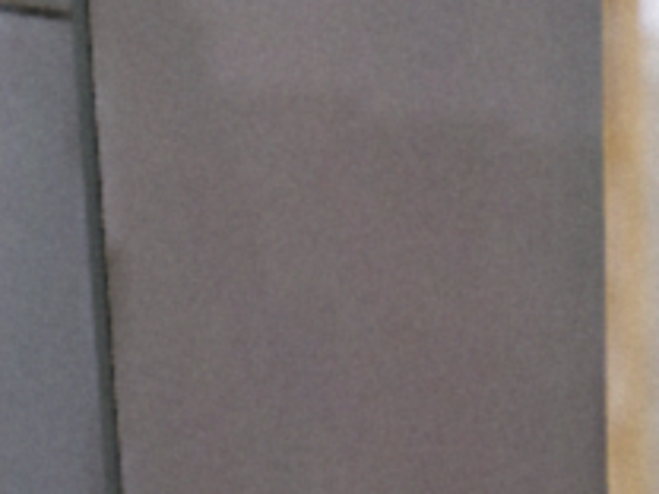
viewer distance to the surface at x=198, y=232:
25.8 cm.
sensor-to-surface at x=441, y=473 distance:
23.7 cm.
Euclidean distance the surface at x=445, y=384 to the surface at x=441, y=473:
1.0 cm.
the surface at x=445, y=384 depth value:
23.4 cm.
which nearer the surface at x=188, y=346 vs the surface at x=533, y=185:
The surface at x=533, y=185.
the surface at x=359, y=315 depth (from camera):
24.1 cm.
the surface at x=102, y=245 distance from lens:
27.2 cm.
